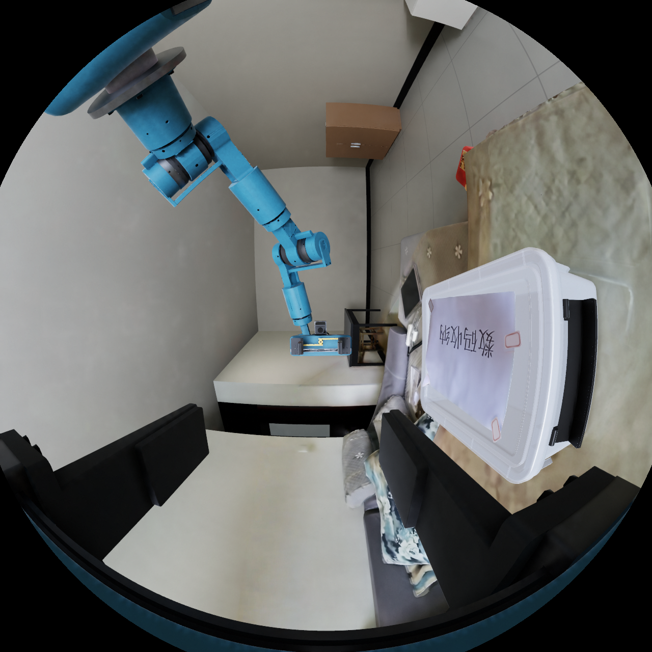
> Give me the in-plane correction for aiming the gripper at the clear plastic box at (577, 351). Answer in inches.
Just 9.2 inches to the right and 0.9 inches up.
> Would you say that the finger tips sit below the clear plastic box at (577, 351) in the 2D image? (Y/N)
Y.
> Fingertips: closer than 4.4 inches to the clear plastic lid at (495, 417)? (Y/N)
N
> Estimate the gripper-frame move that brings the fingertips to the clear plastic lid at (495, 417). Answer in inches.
Using the gripper's own axes, the move from the fingertips to the clear plastic lid at (495, 417) is 7.7 inches to the right, 2.1 inches down and 4.5 inches forward.
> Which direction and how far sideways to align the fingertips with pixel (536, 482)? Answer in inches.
Just about 13.2 inches to the right.
